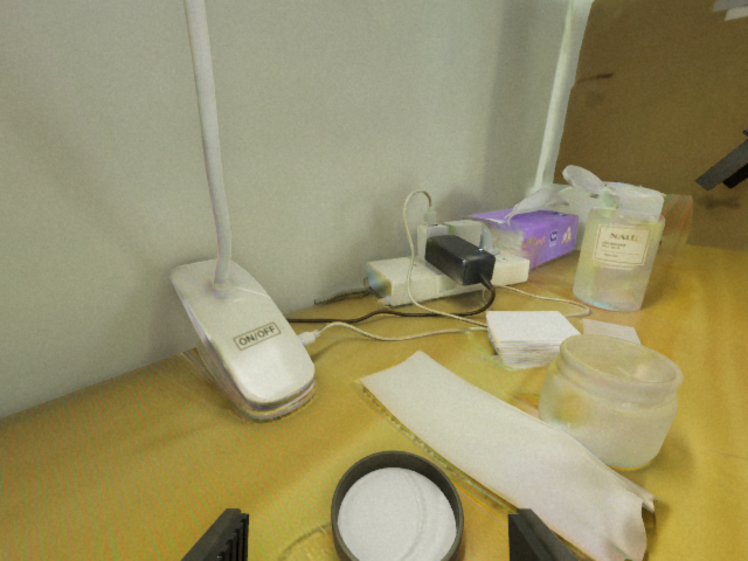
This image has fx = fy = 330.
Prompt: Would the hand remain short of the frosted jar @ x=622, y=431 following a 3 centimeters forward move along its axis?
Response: Yes.

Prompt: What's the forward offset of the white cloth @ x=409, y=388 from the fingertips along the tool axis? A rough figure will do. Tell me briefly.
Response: Looks like 9 centimeters.

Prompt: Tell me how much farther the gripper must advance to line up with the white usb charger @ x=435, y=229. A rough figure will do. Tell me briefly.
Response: Roughly 23 centimeters.

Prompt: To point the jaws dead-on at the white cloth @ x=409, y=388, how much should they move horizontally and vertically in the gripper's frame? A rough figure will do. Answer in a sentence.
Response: Go 2 centimeters to the right and 2 centimeters up.

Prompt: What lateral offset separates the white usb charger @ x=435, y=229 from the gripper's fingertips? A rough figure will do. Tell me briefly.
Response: Should be 6 centimeters to the right.

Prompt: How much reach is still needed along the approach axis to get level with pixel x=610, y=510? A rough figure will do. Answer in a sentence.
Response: It's 2 centimeters.

